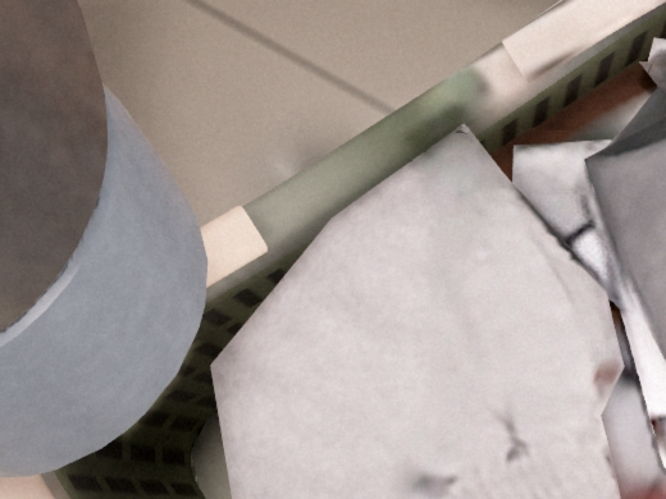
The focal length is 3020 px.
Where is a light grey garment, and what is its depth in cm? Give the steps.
Position in the image: (447, 306)
Endpoints: (225, 347), (616, 336)
Size in pixels = √((616 − 225)² + (347 − 336)²) = 391 px
Physical size ≈ 14.6 cm
Depth = focal length × physical size / size in pixels = 3020 × 14.6 / 391 = 112.8 cm
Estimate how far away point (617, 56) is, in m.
1.183
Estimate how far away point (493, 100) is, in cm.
115.4
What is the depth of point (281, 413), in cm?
111.4
